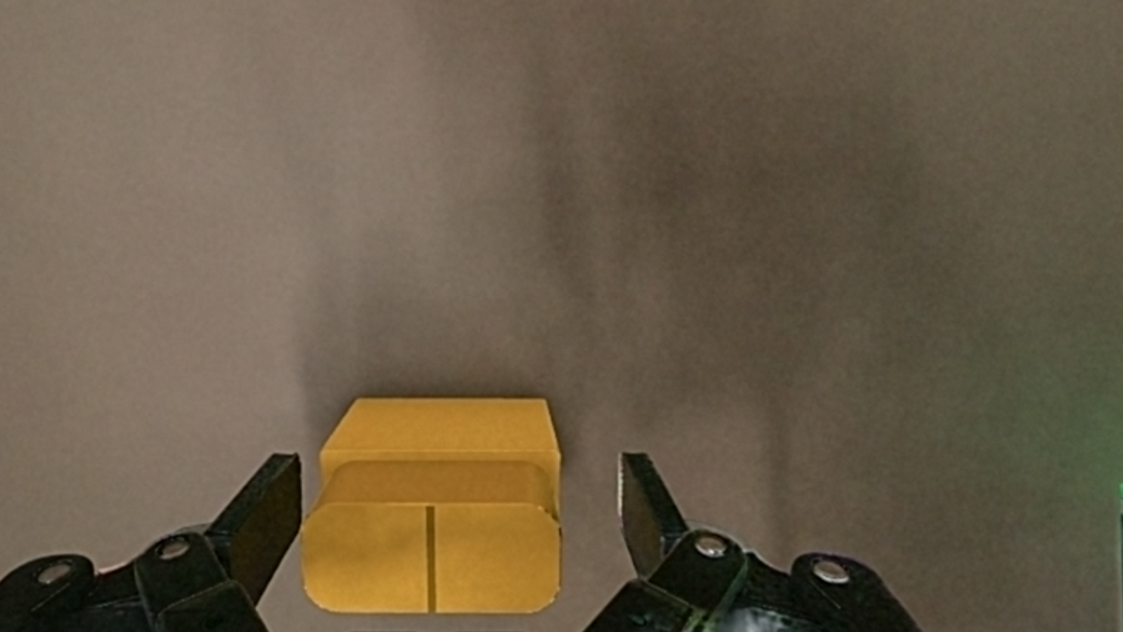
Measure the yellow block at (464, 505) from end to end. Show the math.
Actual size ≈ 5.6 cm
Edges: (313, 505), (558, 505)
Size in pixels = 558 − 313 = 245 px
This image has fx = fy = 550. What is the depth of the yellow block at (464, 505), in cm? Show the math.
Depth = focal length × actual size / size in pixels = 550 × 5.6 / 245 = 12.6 cm
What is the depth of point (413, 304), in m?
0.175
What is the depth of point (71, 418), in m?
0.181
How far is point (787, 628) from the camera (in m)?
0.094
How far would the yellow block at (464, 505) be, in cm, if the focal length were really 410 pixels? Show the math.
Depth = focal length × actual size / size in pixels = 410 × 5.6 / 245 = 9.4 cm
